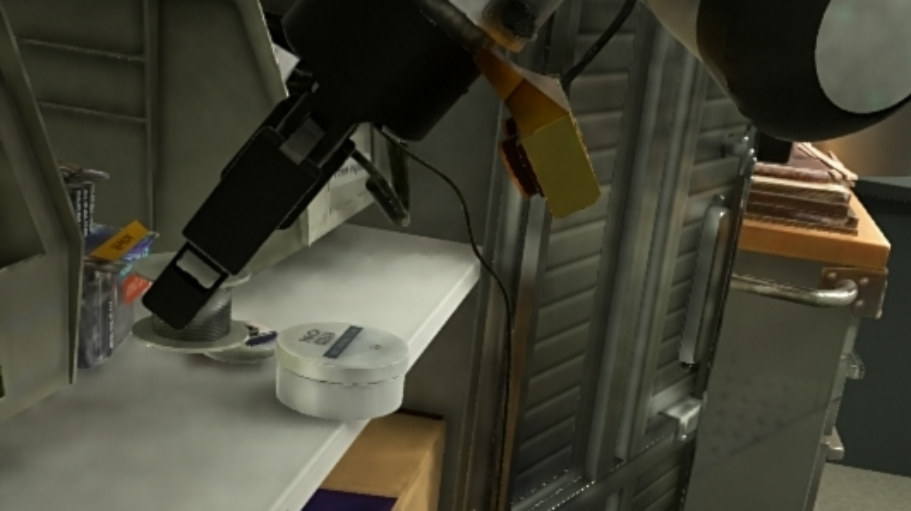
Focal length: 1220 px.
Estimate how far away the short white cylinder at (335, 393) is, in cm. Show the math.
Real span: about 5.9 cm
Endpoints: (276, 389), (401, 398)
Apparent span = sqrt((401 - 276)^2 + (398 - 389)^2) = 125 px
Depth = focal length * real span / apparent span = 1220 * 5.9 / 125 = 57.6 cm
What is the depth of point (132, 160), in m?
0.709
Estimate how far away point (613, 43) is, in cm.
89.1
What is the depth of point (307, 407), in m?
0.569
